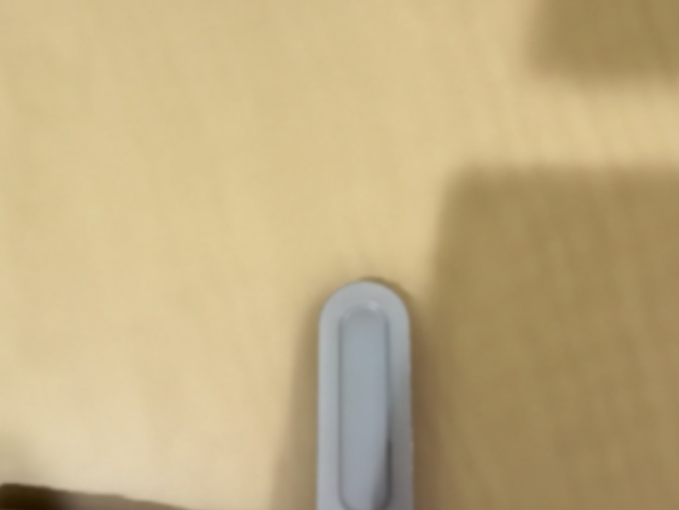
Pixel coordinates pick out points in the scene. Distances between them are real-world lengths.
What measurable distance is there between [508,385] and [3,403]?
4.21 inches

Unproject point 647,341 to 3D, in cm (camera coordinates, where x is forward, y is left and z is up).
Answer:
(18.2, -6.4, -1.8)

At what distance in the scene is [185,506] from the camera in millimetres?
180

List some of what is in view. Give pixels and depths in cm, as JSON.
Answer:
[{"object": "utensil", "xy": [379, 366], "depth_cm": 17.6}]

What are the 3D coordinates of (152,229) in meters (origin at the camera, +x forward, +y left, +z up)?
(0.187, 0.040, 0.005)

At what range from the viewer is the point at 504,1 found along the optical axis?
0.631ft

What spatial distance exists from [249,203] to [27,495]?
7.8 cm

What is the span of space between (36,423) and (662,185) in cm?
14.2

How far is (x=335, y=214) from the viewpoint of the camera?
0.187 metres

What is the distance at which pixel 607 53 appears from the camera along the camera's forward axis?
19.0 cm

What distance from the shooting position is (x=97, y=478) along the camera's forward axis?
0.181 meters

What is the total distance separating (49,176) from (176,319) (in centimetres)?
4.2

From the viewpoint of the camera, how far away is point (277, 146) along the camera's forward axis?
0.189 metres

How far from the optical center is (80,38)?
193mm

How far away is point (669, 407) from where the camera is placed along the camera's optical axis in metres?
0.180
